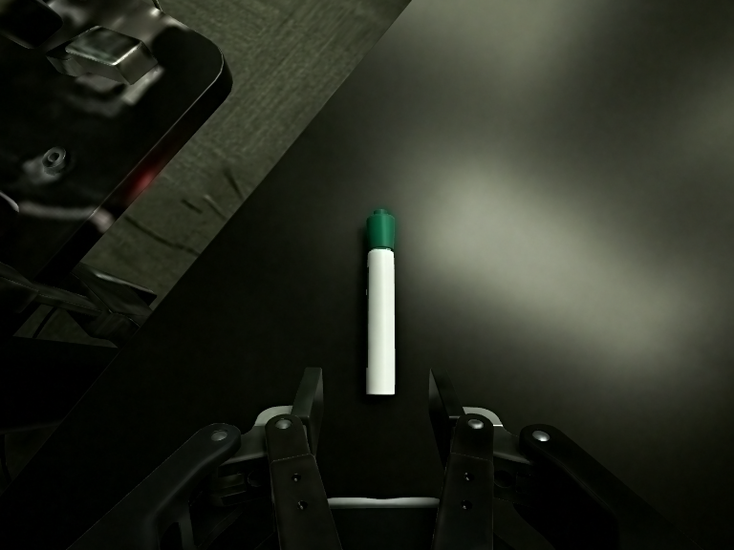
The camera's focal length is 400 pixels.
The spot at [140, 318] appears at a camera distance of 294 mm.
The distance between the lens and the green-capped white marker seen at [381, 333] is 245 mm.
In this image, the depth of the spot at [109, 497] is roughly 239 mm.
